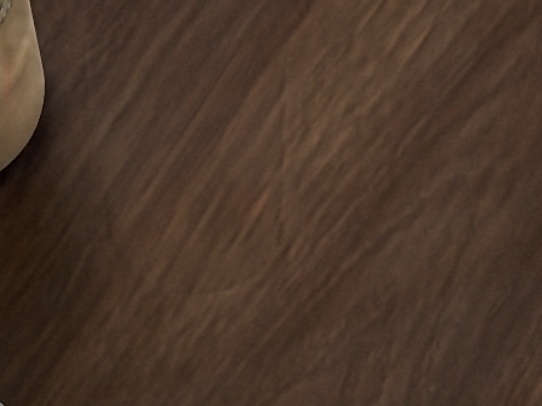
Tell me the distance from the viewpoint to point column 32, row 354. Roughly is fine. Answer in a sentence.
The distance between the lens and point column 32, row 354 is 62 cm.
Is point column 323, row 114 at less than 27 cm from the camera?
nope
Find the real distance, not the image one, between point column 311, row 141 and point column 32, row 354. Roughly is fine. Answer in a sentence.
As the crow flies, point column 311, row 141 to point column 32, row 354 is 13 cm.
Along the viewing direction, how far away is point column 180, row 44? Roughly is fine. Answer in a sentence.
In this image, the depth of point column 180, row 44 is roughly 66 cm.
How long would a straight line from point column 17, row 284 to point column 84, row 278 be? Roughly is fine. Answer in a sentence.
From point column 17, row 284 to point column 84, row 278 it is 2 cm.
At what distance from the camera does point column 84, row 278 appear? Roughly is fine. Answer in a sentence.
The range from the camera to point column 84, row 278 is 63 cm.
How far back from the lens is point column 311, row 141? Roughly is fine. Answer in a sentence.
The distance from the camera to point column 311, row 141 is 65 cm.
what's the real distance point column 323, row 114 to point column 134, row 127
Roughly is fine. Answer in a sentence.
Point column 323, row 114 and point column 134, row 127 are 7 cm apart.
